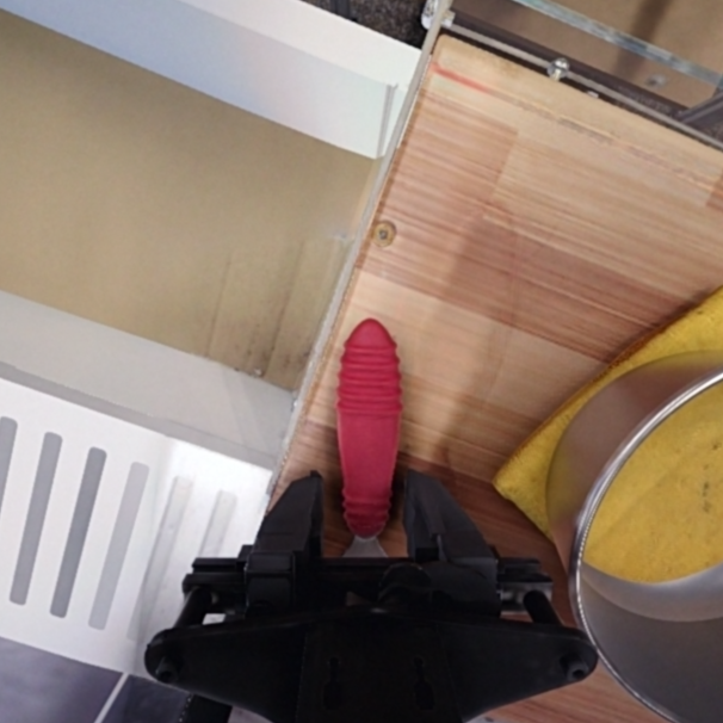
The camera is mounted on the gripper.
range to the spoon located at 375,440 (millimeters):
140
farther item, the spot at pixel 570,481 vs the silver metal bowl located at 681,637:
silver metal bowl located at 681,637
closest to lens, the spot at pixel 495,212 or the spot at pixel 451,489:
spot at pixel 495,212
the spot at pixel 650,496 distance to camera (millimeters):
149
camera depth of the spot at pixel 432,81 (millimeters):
130
